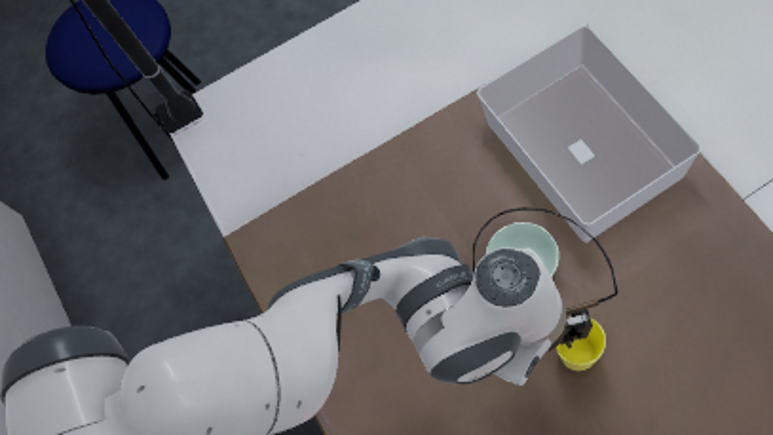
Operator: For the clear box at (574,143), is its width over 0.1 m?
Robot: Yep
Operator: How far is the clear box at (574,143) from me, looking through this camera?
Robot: Approx. 1.38 m
